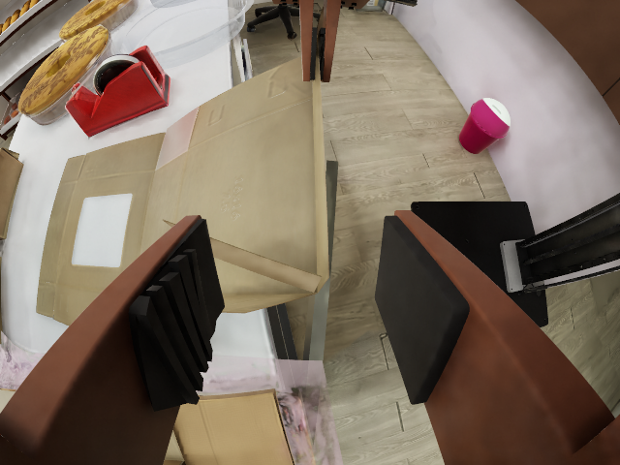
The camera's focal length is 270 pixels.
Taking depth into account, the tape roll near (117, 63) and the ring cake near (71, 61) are 26.1 centimeters apart.
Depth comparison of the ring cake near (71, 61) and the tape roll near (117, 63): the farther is the ring cake.
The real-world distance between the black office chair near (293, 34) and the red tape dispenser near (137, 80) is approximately 168.4 centimeters.
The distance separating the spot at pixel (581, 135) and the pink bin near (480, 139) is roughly 55.9 centimeters.
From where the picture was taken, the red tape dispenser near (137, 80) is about 28.7 centimeters away.
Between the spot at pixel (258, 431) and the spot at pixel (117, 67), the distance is 48.1 centimeters.
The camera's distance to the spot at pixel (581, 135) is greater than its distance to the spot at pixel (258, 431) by 47.6 centimeters.
